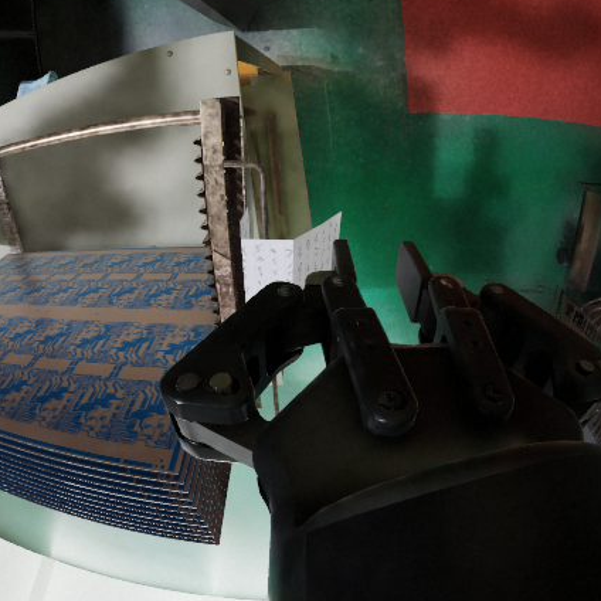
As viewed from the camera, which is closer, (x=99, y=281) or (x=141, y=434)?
(x=141, y=434)

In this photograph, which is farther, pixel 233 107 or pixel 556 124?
pixel 556 124

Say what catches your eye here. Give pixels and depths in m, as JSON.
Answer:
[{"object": "rusty metal rack", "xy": [224, 245], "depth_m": 0.300}]

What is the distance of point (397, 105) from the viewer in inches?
43.63

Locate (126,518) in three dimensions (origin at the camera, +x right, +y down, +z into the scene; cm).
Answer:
(-16.9, 20.9, 28.1)

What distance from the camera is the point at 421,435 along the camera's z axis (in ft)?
0.24

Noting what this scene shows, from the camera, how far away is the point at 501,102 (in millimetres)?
1056

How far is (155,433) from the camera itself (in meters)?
0.25

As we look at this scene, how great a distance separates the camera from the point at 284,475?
0.07 meters

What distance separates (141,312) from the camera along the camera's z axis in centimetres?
38.4

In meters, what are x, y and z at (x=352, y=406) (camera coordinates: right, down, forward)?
(0.012, 0.024, 0.080)

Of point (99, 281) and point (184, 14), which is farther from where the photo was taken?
point (184, 14)

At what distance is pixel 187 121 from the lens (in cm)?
26.8

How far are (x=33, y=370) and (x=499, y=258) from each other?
63.53 inches

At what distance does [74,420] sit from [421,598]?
304mm

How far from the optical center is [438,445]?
0.07 metres

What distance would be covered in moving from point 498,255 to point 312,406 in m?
1.59

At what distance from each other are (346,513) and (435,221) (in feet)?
4.73
